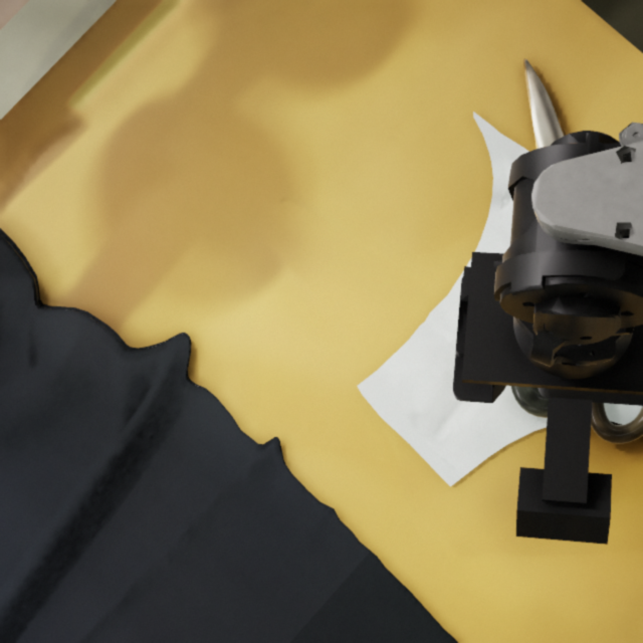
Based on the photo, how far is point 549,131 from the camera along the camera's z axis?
897mm

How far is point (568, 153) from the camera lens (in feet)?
1.80

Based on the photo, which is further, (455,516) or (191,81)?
(191,81)

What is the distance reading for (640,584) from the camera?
0.86m

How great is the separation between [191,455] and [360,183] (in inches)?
8.15

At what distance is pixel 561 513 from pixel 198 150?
40.8 centimetres

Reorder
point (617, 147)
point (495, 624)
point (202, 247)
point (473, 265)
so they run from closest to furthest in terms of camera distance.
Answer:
1. point (617, 147)
2. point (473, 265)
3. point (495, 624)
4. point (202, 247)

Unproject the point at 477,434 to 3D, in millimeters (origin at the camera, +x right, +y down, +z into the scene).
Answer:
(97, 70, 886)

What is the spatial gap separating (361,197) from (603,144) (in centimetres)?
38.3

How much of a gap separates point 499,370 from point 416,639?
26.0 cm

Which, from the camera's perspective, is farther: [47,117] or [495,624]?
[47,117]

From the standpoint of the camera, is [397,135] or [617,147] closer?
[617,147]

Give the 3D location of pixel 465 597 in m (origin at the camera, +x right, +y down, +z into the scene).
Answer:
(0.089, 0.170, 0.876)

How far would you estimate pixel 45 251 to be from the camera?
95.4 centimetres

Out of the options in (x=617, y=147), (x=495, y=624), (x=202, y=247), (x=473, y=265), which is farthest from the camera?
(x=202, y=247)

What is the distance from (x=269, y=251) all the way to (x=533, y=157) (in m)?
0.39

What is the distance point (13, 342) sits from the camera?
93.6 cm

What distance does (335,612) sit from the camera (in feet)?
2.90

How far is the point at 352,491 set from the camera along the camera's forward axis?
89.7 centimetres

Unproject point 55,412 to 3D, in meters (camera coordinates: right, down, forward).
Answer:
(-0.173, 0.059, 0.924)

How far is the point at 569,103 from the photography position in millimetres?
906

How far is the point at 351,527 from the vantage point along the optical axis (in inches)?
35.20

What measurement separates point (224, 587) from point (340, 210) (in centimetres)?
25.2
